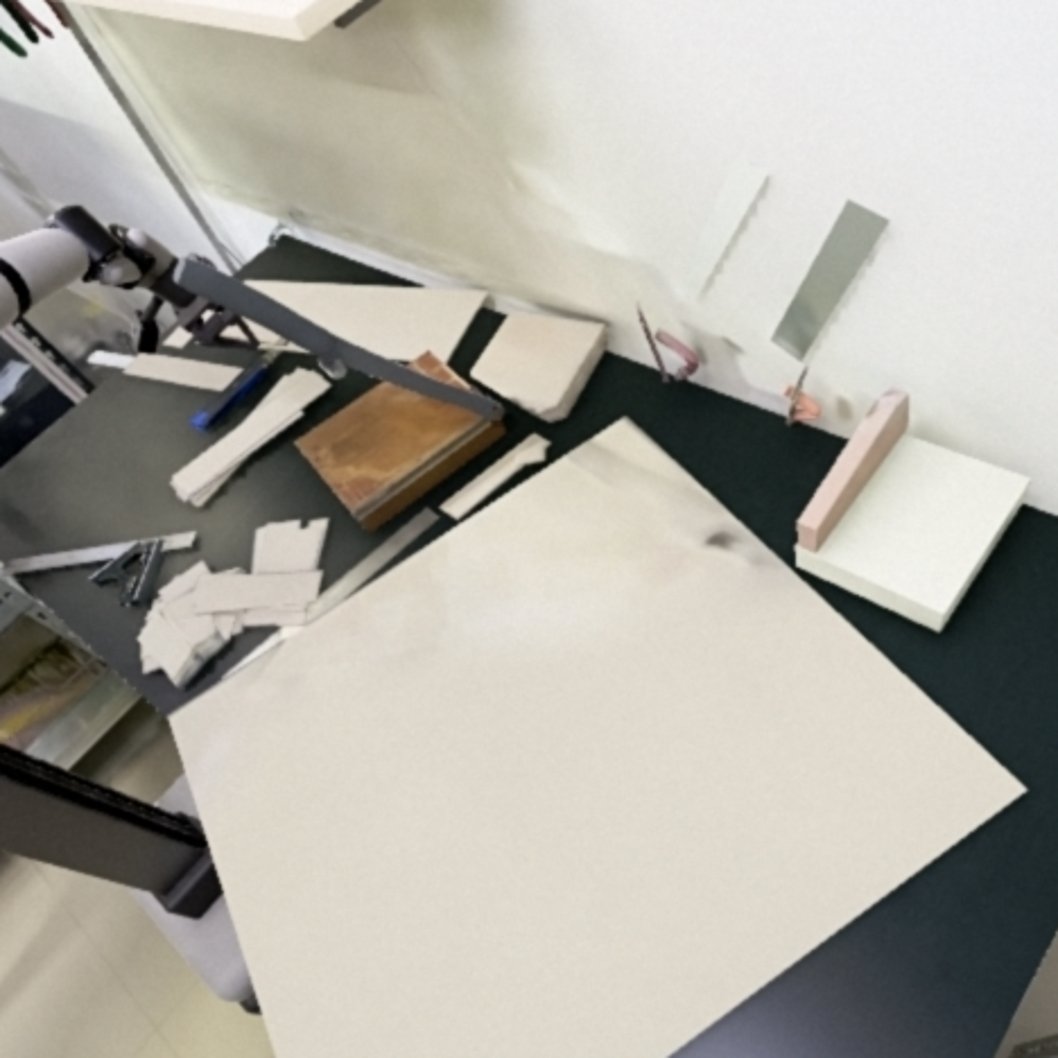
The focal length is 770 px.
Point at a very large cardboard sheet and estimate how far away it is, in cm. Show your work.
Location: (708, 799)
Edges: (259, 1003), (813, 592)
Size in the image = √((813 - 259)² + (1003 - 592)²) = 690 px
True size ≈ 66.9 cm
Distance from the camera = focal length · true size / size in the image = 770 · 66.9 / 690 = 74.7 cm
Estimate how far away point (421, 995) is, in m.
0.691
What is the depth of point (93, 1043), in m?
1.599
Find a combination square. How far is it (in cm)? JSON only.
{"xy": [132, 588], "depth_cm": 101.0}
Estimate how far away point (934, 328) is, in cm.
75.0
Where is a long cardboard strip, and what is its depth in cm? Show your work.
Location: (218, 455)
Edges: (181, 486), (322, 377)
Size in the image = √((322 - 181)² + (486 - 377)²) = 178 px
True size ≈ 25.2 cm
Distance from the camera = focal length · true size / size in the image = 770 · 25.2 / 178 = 109.0 cm
